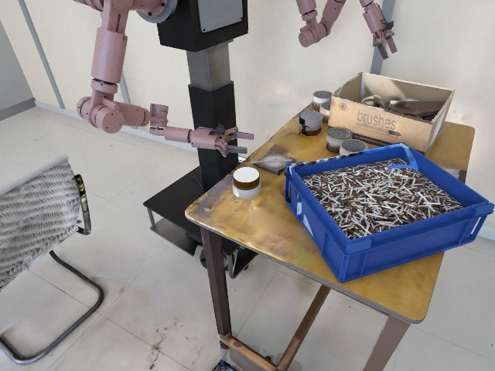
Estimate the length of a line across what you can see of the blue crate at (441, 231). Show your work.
True size ~ 38.1 cm
Edges: (304, 227), (457, 178)
Size in pixels = sqrt((457 - 304)**2 + (227 - 178)**2) = 161 px
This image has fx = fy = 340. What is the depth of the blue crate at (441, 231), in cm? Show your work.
Distance = focal length * true size / size in pixels = 340 * 38.1 / 161 = 80.5 cm
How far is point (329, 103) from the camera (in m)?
1.330
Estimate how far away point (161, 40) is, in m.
1.209
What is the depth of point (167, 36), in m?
1.179
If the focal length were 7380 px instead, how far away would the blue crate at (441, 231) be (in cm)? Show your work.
Distance = focal length * true size / size in pixels = 7380 * 38.1 / 161 = 1746.4 cm
